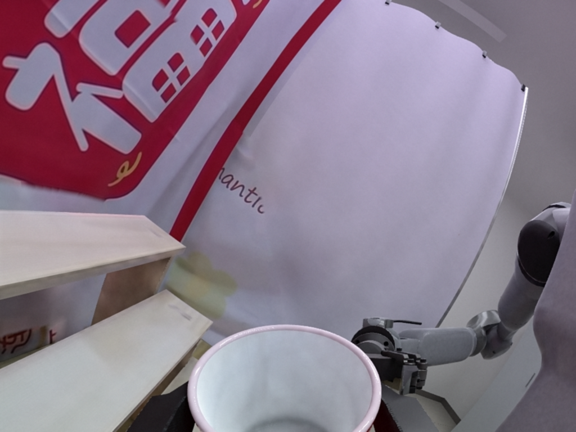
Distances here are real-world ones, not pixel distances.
The spot at column 520, row 124 lies at a distance from the spot at column 294, row 355 of about 89.6 centimeters.
The spot at column 182, row 333 has a depth from the camera of 21.5 centimeters.
The Euclidean distance from the spot at column 239, row 345 to the spot at column 182, row 333 measures 13.2 centimeters.
In camera coordinates, the spot at column 239, row 345 has a depth of 11.8 centimeters.
The straight-line distance between the spot at column 196, row 397 and the spot at column 125, row 386 is 9.2 centimeters.
The spot at column 560, row 302 has a depth from the camera of 14.2 centimeters.
